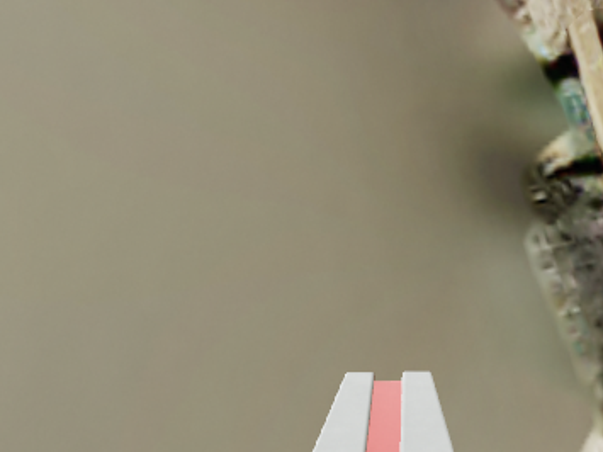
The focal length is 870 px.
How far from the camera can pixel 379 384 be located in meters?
0.139

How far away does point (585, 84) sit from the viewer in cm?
148.3

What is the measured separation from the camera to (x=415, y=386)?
0.135 meters

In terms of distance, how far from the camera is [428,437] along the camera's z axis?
117 millimetres

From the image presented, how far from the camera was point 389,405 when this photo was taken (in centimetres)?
13.1

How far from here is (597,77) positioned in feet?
4.745

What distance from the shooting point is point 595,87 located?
1.455 meters
